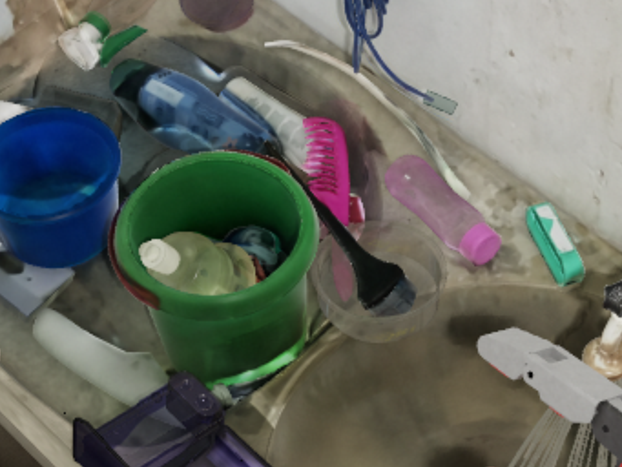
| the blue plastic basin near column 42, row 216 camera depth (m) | 1.77 |
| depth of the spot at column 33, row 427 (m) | 1.55 |
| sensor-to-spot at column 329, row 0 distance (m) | 1.80 |
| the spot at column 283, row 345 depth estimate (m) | 1.61 |
